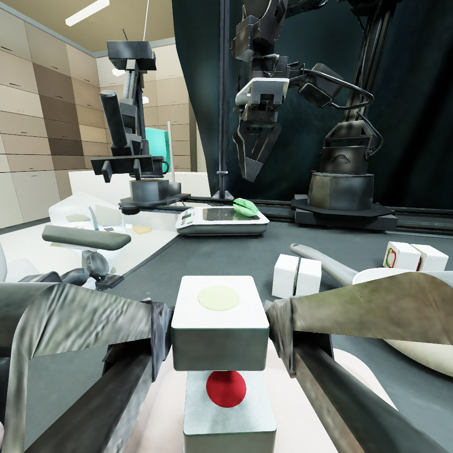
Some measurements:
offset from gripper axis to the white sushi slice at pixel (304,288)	3.6 in right, 0.7 in down.
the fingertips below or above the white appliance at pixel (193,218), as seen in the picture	Below.
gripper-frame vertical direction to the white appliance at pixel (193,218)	Up.
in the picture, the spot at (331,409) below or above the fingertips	Below.
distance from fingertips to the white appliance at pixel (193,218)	13.3 in.
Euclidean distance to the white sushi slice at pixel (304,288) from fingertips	6.0 in.
